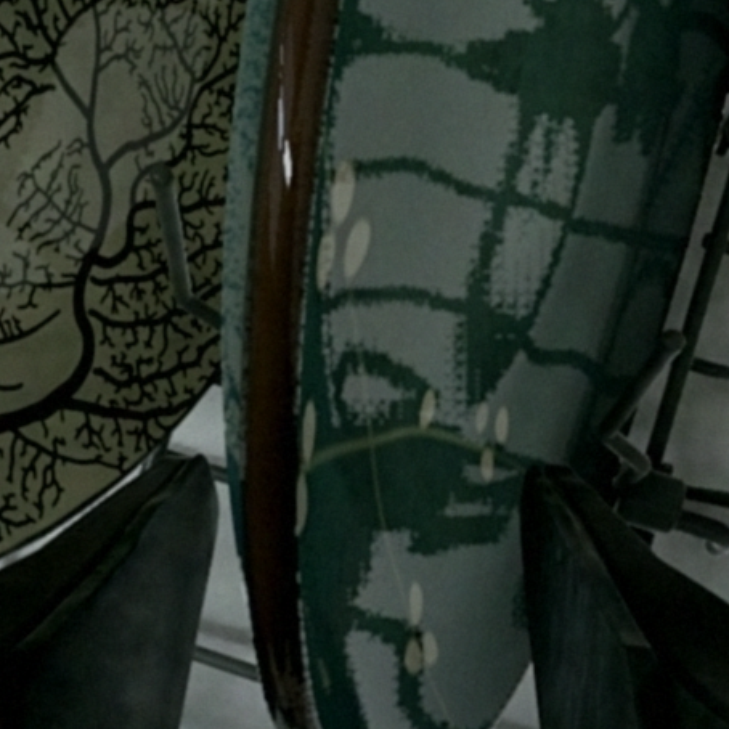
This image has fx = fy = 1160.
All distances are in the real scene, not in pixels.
Straight-line distance, the spot at <299, 10> to the spot at <694, 639>: 5.3 centimetres.
The photo places the spot at <190, 69> at a depth of 24.1 centimetres.
By my estimate, the spot at <633, 432> is 30.0 centimetres from the camera.
